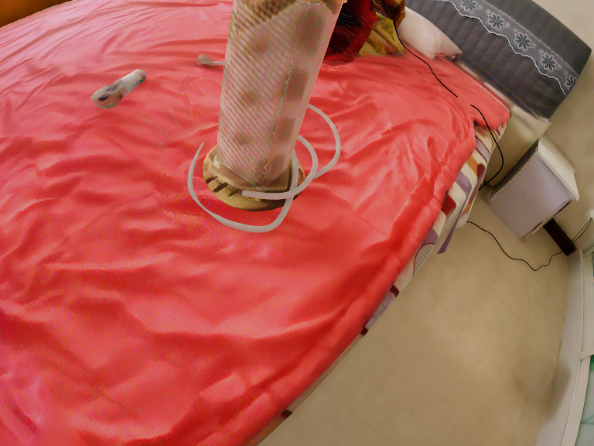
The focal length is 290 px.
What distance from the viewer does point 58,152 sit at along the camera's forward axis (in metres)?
0.32

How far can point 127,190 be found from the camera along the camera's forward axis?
0.32m

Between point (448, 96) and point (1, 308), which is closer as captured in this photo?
point (1, 308)

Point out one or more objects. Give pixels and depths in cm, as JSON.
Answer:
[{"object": "pillow", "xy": [419, 32], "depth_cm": 107.5}]

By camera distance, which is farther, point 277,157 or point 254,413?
point 277,157

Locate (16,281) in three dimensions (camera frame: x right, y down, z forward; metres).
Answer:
(-0.320, 0.067, 0.213)

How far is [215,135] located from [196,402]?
35.5cm

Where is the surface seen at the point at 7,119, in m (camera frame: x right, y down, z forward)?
(-0.563, -0.201, 0.329)

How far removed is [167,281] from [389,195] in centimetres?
33.1

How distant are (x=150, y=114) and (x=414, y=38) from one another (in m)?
1.25

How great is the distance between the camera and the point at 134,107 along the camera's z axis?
1.348 feet

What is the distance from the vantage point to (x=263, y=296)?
0.959 ft

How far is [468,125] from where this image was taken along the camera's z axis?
0.71 meters

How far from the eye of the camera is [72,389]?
181 millimetres

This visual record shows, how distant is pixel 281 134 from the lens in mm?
290

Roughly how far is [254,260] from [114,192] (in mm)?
202

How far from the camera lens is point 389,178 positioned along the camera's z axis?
45.3cm

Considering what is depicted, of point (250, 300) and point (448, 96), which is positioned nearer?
point (250, 300)
